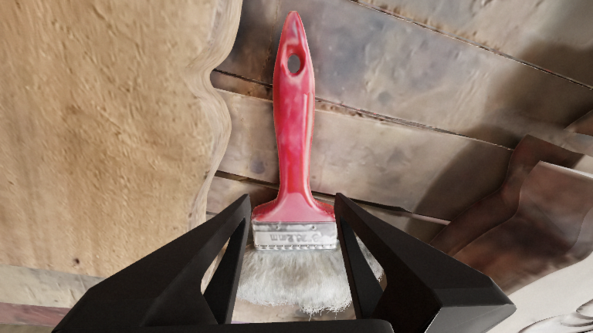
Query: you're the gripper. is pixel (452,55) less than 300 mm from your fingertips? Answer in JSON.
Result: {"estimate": true}
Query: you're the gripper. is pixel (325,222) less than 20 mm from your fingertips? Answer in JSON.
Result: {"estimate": false}
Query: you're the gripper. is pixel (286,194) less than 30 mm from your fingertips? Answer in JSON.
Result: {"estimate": true}
